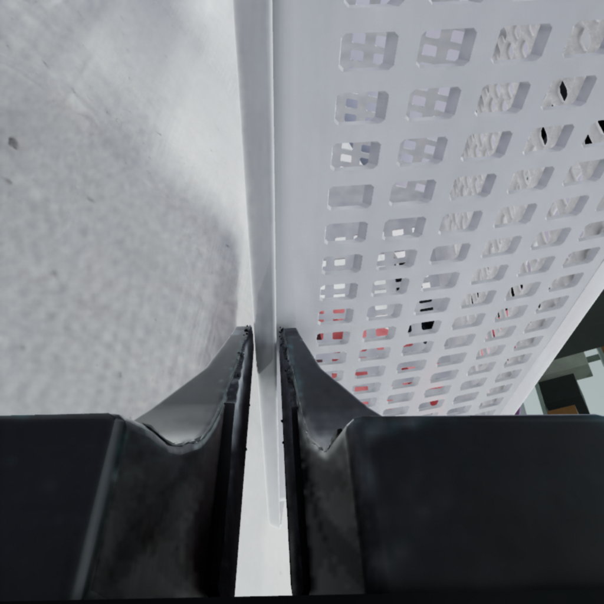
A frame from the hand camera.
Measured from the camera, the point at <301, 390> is 3.9 inches away.
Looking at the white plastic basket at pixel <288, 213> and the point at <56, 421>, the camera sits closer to the point at <56, 421>.
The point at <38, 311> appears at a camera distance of 10.0 inches.
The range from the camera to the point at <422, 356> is 6.9 inches.
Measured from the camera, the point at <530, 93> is 4.1 inches away.
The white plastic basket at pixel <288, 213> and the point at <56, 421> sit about 3.5 inches from each other.
